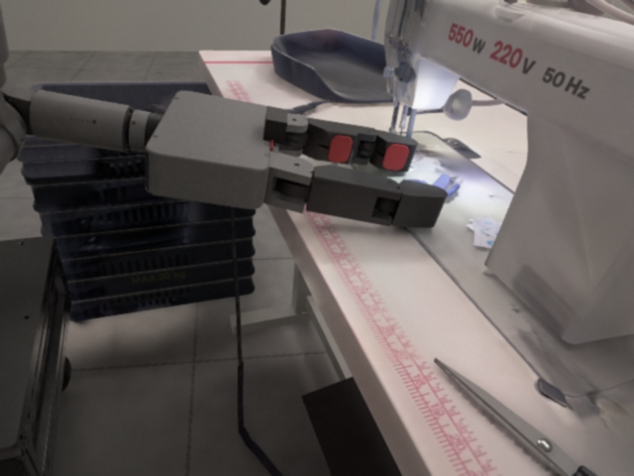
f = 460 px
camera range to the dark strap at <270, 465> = 41.3 in.
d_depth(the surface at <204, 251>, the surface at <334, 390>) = 10.5 in.
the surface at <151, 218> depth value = 49.2 in.
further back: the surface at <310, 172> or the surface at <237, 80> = The surface at <237, 80>.
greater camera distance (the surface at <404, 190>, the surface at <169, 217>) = The surface at <169, 217>.
